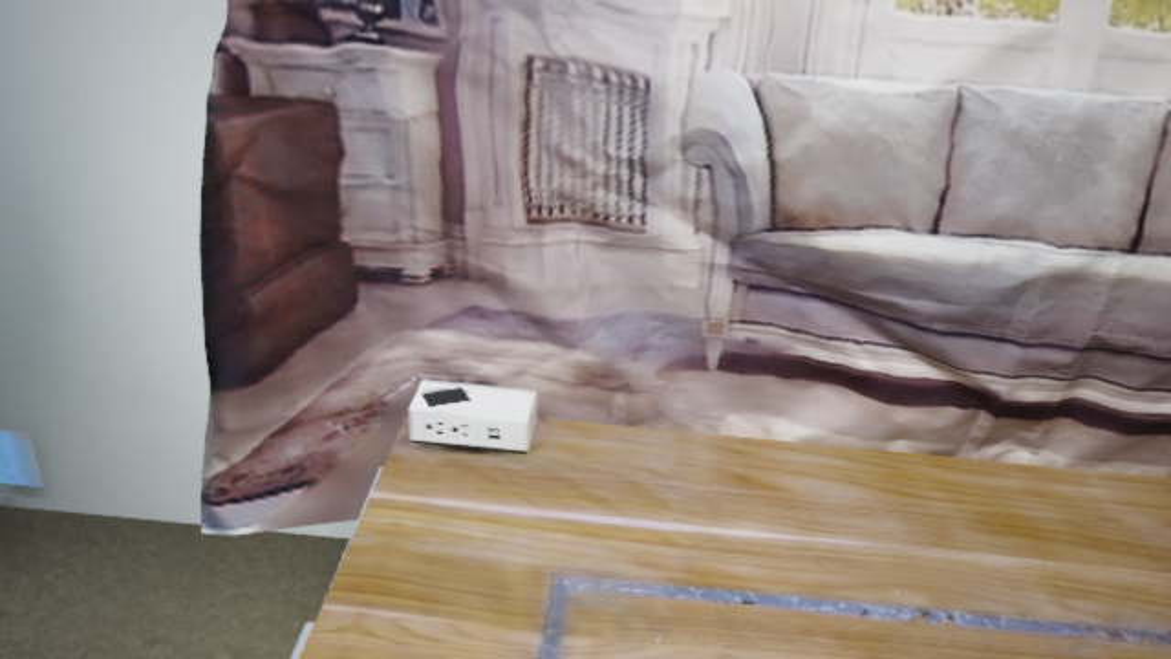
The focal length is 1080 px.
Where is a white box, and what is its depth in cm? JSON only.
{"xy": [449, 407], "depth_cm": 123.4}
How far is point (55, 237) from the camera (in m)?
2.071
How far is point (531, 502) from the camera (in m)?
1.166
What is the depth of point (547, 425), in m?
1.293
